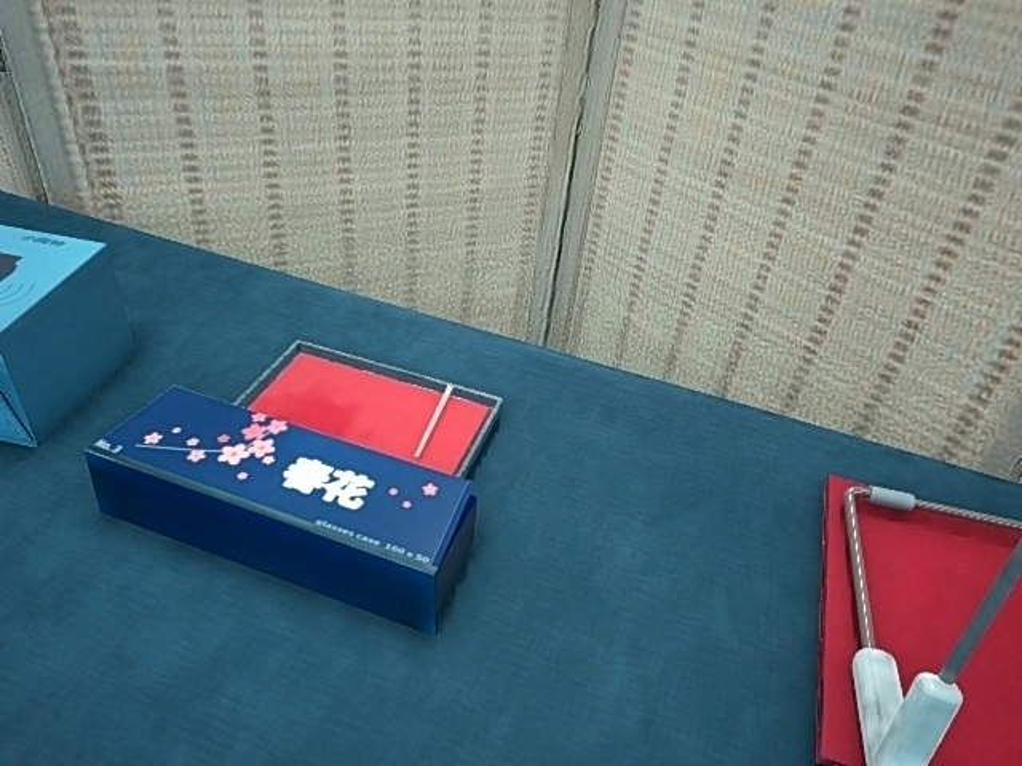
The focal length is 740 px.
gripper aperture needed for the dark blue box at pixel x=289, y=490?
1) 46 millimetres
2) 91 millimetres
3) 65 millimetres
4) 33 millimetres
3
I'd like the real length of the dark blue box at pixel x=289, y=490, please.
1) 282 millimetres
2) 480 millimetres
3) 815 millimetres
4) 166 millimetres
4
How far off is the dark blue box at pixel x=289, y=490 from whoever took this picture?
1) 175 millimetres
2) 310 millimetres
2
